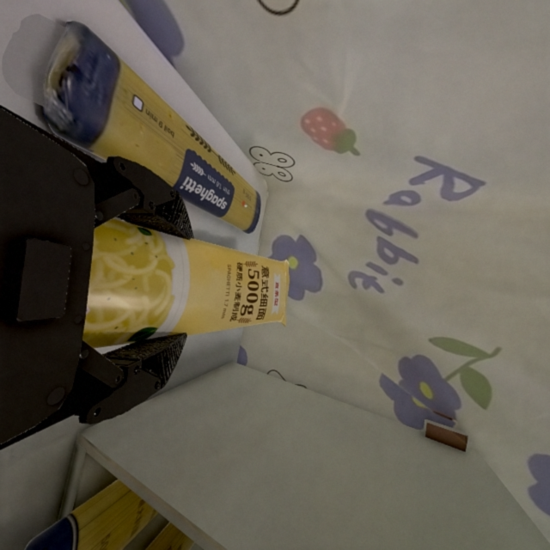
the spot at pixel x=293, y=480 depth value ... 7.5 inches
the spot at pixel x=137, y=145 depth value ... 6.9 inches
the spot at pixel x=95, y=354 depth value ... 3.5 inches
the spot at pixel x=82, y=100 depth value ... 5.4 inches
the spot at pixel x=223, y=514 depth value ... 6.0 inches
the spot at pixel x=407, y=441 depth value ... 11.1 inches
the spot at pixel x=231, y=510 distance to camera ... 6.2 inches
